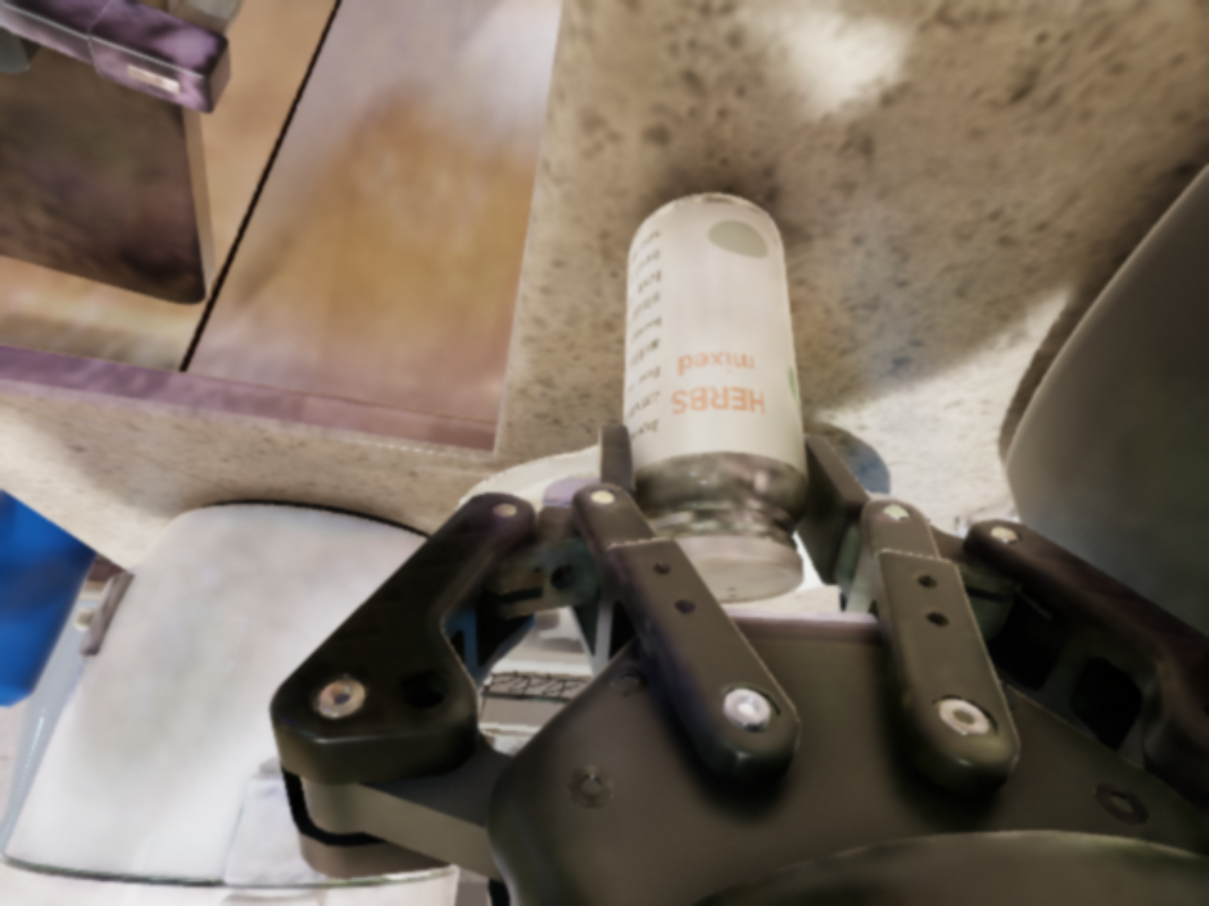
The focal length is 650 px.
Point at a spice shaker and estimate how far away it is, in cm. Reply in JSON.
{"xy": [698, 387], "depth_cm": 15.2}
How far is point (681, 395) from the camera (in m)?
0.153
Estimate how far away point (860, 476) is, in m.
0.355
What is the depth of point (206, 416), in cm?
34.7
